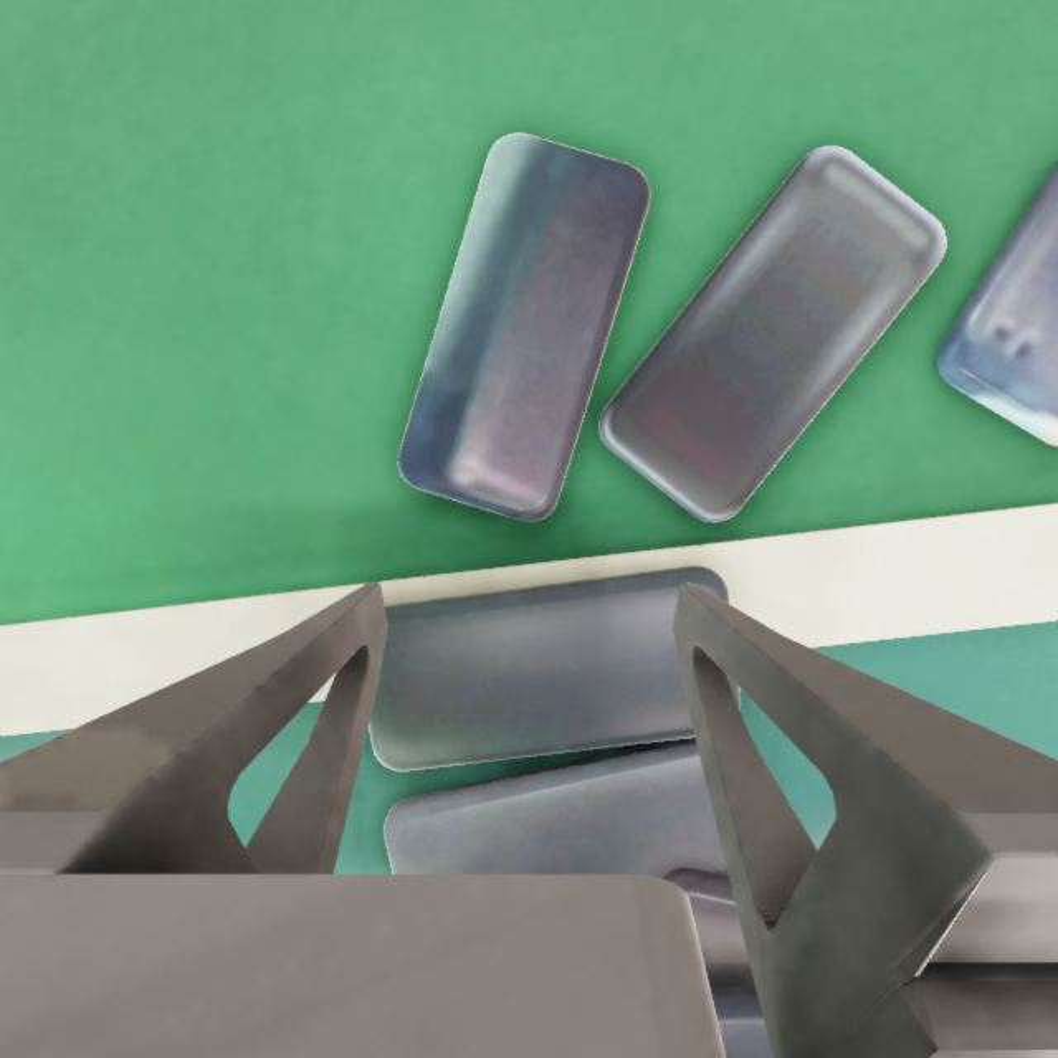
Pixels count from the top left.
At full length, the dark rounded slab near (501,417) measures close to 11.8 centimetres.
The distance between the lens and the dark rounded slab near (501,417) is 16.4 centimetres.
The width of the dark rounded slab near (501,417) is 5.4 centimetres.
